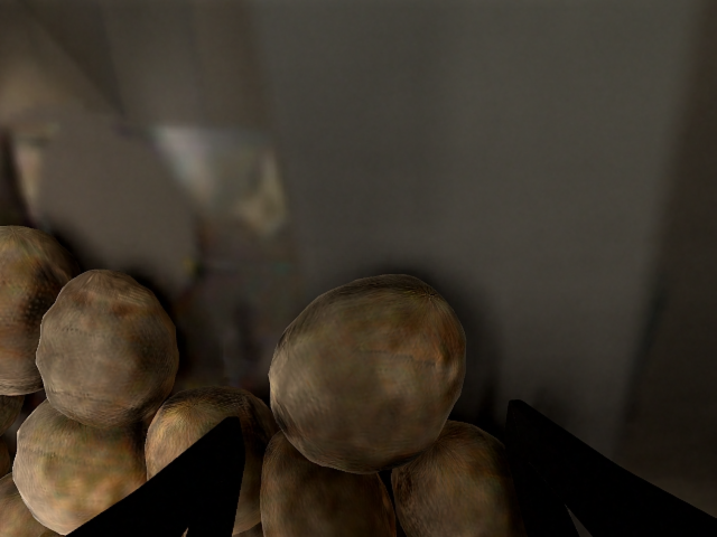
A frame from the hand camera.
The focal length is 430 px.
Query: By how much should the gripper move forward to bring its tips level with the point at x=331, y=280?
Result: About 2.7 cm
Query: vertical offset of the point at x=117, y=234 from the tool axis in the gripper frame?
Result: 3.7 cm up
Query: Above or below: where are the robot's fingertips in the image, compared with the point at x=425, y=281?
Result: Below
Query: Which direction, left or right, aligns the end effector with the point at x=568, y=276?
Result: Right
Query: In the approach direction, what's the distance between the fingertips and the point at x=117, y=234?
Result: About 4.1 cm
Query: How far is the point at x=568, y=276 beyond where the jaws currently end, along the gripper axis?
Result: About 1.4 cm
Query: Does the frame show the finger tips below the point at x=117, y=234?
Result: Yes
